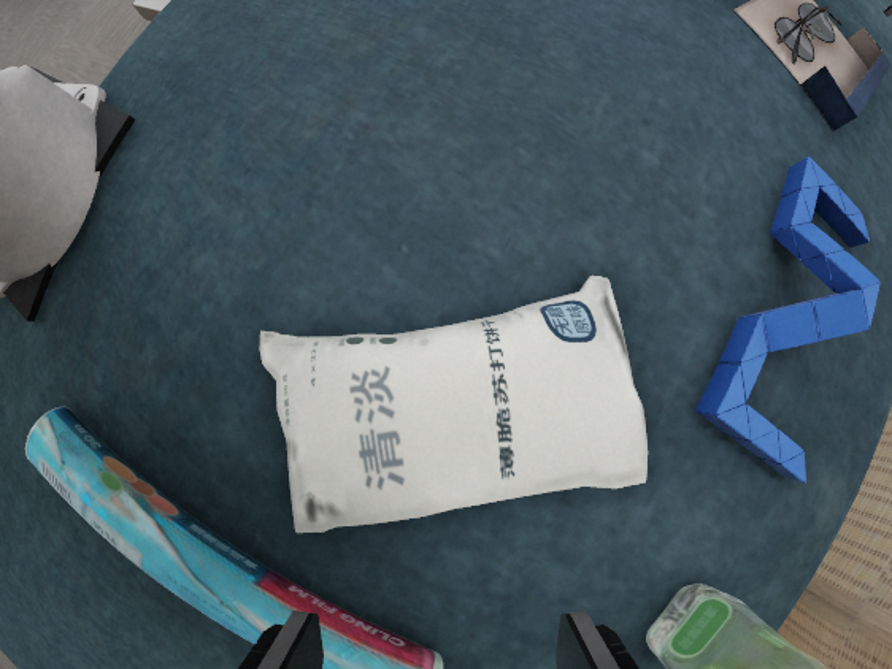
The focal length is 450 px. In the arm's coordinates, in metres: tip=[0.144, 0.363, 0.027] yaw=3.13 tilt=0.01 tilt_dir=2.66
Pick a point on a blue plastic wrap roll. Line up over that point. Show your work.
Blue plastic wrap roll: pixel (235, 579)
Spot straight below the gripper: (439, 507)
Gap right in the picture ≈ -0.112 m
Gap up in the picture ≈ -0.039 m
Picture right, in the arm's axes = (cos(yaw), sin(yaw)) = (cos(3.13), sin(3.13)) = (-1.000, 0.012)
Picture up, in the arm's axes = (-sin(yaw), cos(yaw)) = (-0.012, -1.000)
Move = gap right × picture right + gap up × picture up = -0.112 × (-1.000, 0.012) + (-0.039) × (-0.012, -1.000) = (0.112, 0.038) m
Goal = tip + move = (0.144, 0.363) + (0.112, 0.038) = (0.256, 0.401) m
Distance to move = √(0.112² + 0.038²) = 0.118 m
Already lined up (within 0.02 m)? 0.118 ≥ 0.02, so no
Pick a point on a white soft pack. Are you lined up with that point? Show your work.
White soft pack: pixel (467, 409)
Spot straight below the gripper: (439, 507)
Gap right in the picture ≈ 0.013 m
Gap up in the picture ≈ 0.059 m
Picture right, in the arm's axes = (cos(yaw), sin(yaw)) = (cos(3.13), sin(3.13)) = (-1.000, 0.012)
Picture up, in the arm's axes = (-sin(yaw), cos(yaw)) = (-0.012, -1.000)
Move = gap right × picture right + gap up × picture up = 0.013 × (-1.000, 0.012) + 0.059 × (-0.012, -1.000) = (-0.014, -0.059) m
Goal = tip + move = (0.144, 0.363) + (-0.014, -0.059) = (0.130, 0.304) m
Distance to move = √((-0.014)² + (-0.059)²) = 0.061 m
Lined up (within 0.02 m)? 0.061 ≥ 0.02, so no
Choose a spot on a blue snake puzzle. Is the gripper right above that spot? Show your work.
Blue snake puzzle: pixel (749, 330)
Spot straight below the gripper: (439, 507)
Gap right in the picture ≈ 0.185 m
Gap up in the picture ≈ 0.097 m
Picture right, in the arm's axes = (cos(yaw), sin(yaw)) = (cos(3.13), sin(3.13)) = (-1.000, 0.012)
Picture up, in the arm's axes = (-sin(yaw), cos(yaw)) = (-0.012, -1.000)
Move = gap right × picture right + gap up × picture up = 0.185 × (-1.000, 0.012) + 0.097 × (-0.012, -1.000) = (-0.186, -0.095) m
Goal = tip + move = (0.144, 0.363) + (-0.186, -0.095) = (-0.042, 0.268) m
Distance to move = √((-0.186)² + (-0.095)²) = 0.209 m
Lined up (within 0.02 m)? 0.209 ≥ 0.02, so no
